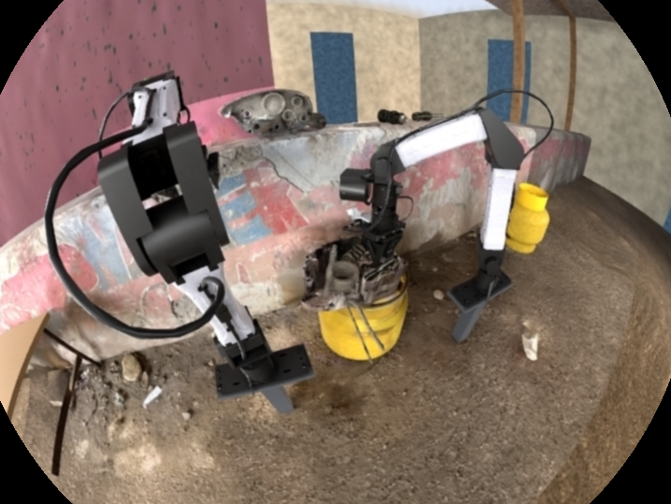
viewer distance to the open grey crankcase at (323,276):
64.6 cm.
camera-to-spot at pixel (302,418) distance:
58.9 cm.
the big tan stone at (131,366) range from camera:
62.0 cm.
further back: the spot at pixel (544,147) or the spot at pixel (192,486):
The spot at pixel (544,147).
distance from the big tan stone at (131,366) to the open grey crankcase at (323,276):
77.8 cm.
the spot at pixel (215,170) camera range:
41.3 cm.
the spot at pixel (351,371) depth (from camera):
70.6 cm.
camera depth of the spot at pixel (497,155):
37.3 cm.
